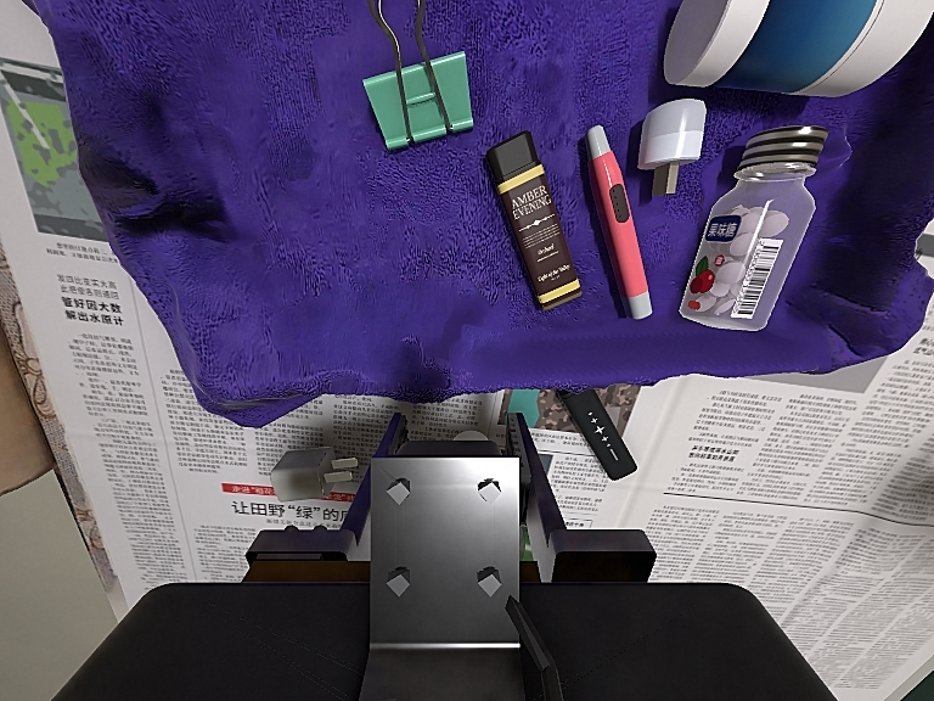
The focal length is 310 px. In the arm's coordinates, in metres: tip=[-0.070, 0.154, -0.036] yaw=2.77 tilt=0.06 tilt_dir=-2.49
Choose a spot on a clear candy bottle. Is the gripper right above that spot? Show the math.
Clear candy bottle: at (759, 261)
Spot straight below the gripper: (457, 384)
Error right in the image: about 0.139 m
Error up in the image: about 0.079 m
Image right, in the arm's axes = (cos(yaw), sin(yaw)) = (cos(2.77), sin(2.77)) = (-0.932, 0.363)
Image up, in the arm's axes = (-sin(yaw), cos(yaw)) = (-0.363, -0.932)
Move = error right * image right + error up * image up = 0.139 * (-0.932, 0.363) + 0.079 * (-0.363, -0.932) = (-0.158, -0.023) m
New position = tip + move = (-0.070, 0.154) + (-0.158, -0.023) = (-0.228, 0.131) m
Distance to move = sqrt((-0.158)^2 + (-0.023)^2) = 0.160 m
Lined up (within 0.02 m)? 0.160 >= 0.02, so no
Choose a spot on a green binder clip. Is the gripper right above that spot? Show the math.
Green binder clip: at (431, 100)
Spot straight below the gripper: (457, 384)
Error right in the image: about -0.010 m
Error up in the image: about 0.143 m
Image right, in the arm's axes = (cos(yaw), sin(yaw)) = (cos(2.77), sin(2.77)) = (-0.932, 0.363)
Image up, in the arm's axes = (-sin(yaw), cos(yaw)) = (-0.363, -0.932)
Move = error right * image right + error up * image up = -0.010 * (-0.932, 0.363) + 0.143 * (-0.363, -0.932) = (-0.043, -0.137) m
New position = tip + move = (-0.070, 0.154) + (-0.043, -0.137) = (-0.113, 0.017) m
Distance to move = sqrt((-0.043)^2 + (-0.137)^2) = 0.144 m
Lined up (within 0.02 m)? 0.144 >= 0.02, so no
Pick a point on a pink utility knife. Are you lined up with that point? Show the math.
Pink utility knife: at (607, 174)
Spot straight below the gripper: (457, 384)
Error right in the image: about 0.069 m
Error up in the image: about 0.116 m
Image right, in the arm's axes = (cos(yaw), sin(yaw)) = (cos(2.77), sin(2.77)) = (-0.932, 0.363)
Image up, in the arm's axes = (-sin(yaw), cos(yaw)) = (-0.363, -0.932)
Move = error right * image right + error up * image up = 0.069 * (-0.932, 0.363) + 0.116 * (-0.363, -0.932) = (-0.106, -0.083) m
New position = tip + move = (-0.070, 0.154) + (-0.106, -0.083) = (-0.176, 0.071) m
Distance to move = sqrt((-0.106)^2 + (-0.083)^2) = 0.135 m
Lined up (within 0.02 m)? 0.135 >= 0.02, so no
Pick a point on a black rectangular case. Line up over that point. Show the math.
Black rectangular case: at (592, 415)
Spot straight below the gripper: (457, 384)
Error right in the image: about 0.087 m
Error up in the image: about -0.019 m
Image right, in the arm's axes = (cos(yaw), sin(yaw)) = (cos(2.77), sin(2.77)) = (-0.932, 0.363)
Image up, in the arm's axes = (-sin(yaw), cos(yaw)) = (-0.363, -0.932)
Move = error right * image right + error up * image up = 0.087 * (-0.932, 0.363) + (-0.019) * (-0.363, -0.932) = (-0.074, 0.049) m
New position = tip + move = (-0.070, 0.154) + (-0.074, 0.049) = (-0.144, 0.203) m
Distance to move = sqrt((-0.074)^2 + 0.049^2) = 0.089 m
Lined up before moving (within 0.02 m)? 0.089 >= 0.02, so no
